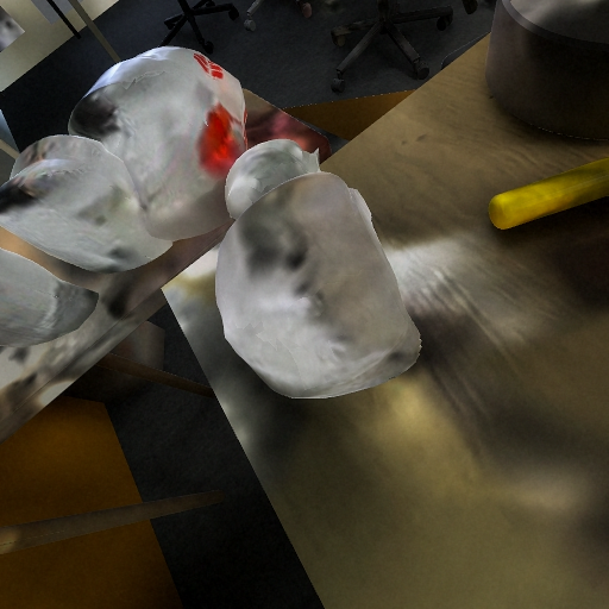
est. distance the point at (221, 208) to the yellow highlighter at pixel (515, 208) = 233 millimeters
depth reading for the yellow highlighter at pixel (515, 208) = 161 millimeters
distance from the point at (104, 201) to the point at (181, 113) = 98 millimeters
